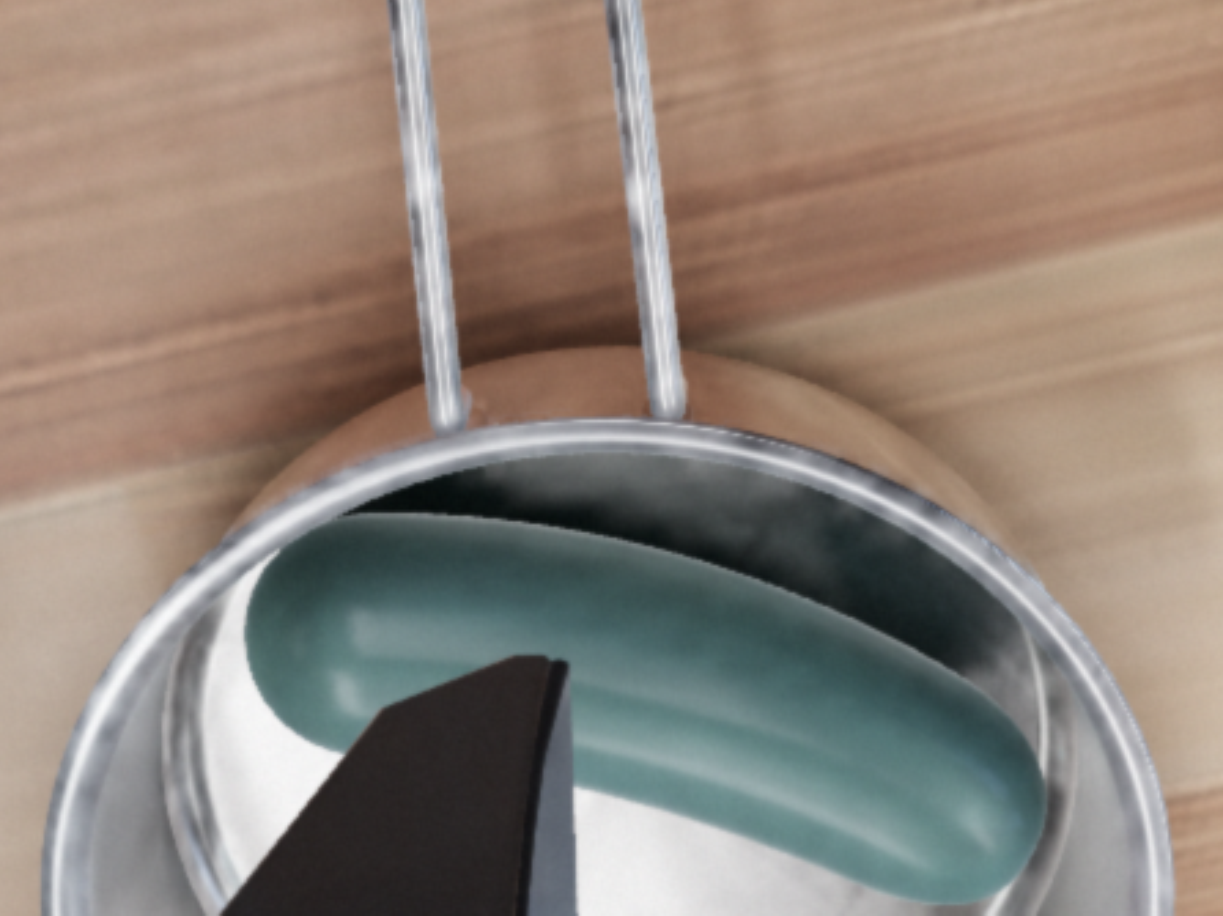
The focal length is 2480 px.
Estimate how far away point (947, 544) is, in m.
0.205
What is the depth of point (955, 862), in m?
0.219
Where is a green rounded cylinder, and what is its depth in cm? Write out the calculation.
Location: (382, 599)
Endpoints: (252, 587), (1046, 793)
Apparent span = sqrt((1046 - 252)^2 + (793 - 587)^2) = 820 px
Actual span: about 7.2 cm
Depth = focal length * actual span / apparent span = 2480 * 7.2 / 820 = 21.8 cm
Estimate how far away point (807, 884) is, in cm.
25.0
